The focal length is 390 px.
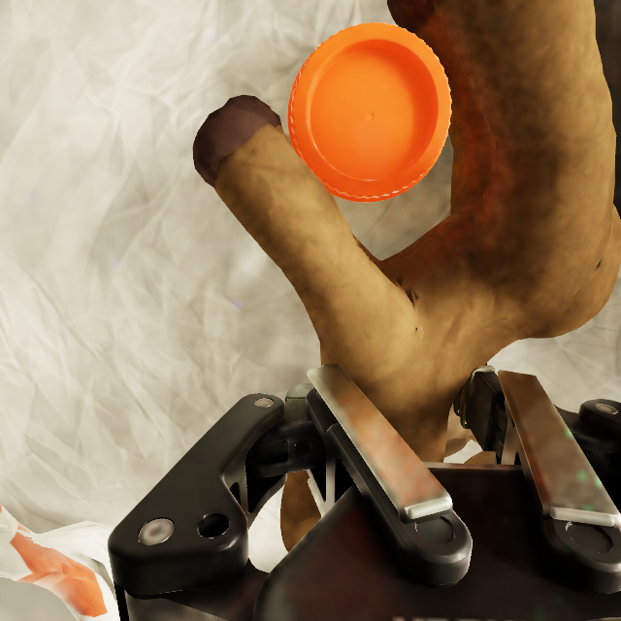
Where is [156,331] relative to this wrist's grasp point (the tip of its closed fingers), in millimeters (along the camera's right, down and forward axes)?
(-113, -14, 31)

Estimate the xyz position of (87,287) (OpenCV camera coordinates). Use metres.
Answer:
(-0.109, -0.011, 0.193)

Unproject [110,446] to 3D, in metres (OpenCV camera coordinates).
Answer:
(-0.109, 0.074, 0.215)

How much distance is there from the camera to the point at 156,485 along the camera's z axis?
0.082m

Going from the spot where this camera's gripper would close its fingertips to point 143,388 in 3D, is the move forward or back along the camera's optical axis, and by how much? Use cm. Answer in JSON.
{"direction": "forward", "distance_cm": 3.9}

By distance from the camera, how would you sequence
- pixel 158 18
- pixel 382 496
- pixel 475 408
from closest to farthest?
1. pixel 382 496
2. pixel 475 408
3. pixel 158 18

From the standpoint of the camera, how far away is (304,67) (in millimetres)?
117

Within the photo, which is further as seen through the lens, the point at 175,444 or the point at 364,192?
the point at 175,444

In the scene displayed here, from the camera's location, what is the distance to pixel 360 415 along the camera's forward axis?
93 mm

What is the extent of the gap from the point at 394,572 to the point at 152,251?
167 mm

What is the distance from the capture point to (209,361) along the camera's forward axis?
0.201 metres

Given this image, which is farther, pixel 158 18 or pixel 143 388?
pixel 143 388

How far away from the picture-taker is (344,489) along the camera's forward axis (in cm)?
9.7

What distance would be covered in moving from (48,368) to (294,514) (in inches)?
5.78

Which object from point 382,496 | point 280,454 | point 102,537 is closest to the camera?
point 382,496

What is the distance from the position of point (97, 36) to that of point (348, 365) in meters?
0.171

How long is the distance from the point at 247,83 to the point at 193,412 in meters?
0.160

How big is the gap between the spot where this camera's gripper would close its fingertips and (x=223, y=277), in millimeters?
90

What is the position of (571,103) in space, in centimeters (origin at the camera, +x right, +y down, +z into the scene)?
(5.6, -4.4, 8.5)

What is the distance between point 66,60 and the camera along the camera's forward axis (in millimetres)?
168

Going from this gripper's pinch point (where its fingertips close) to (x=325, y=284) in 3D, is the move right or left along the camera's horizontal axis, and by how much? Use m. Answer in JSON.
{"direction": "left", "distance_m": 0.032}

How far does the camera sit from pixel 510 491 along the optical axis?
0.083 metres

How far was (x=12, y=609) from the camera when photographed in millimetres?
250

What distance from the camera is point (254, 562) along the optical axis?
233mm

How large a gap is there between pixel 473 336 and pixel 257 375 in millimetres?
112

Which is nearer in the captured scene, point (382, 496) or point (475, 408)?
point (382, 496)

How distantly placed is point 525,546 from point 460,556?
1.8cm
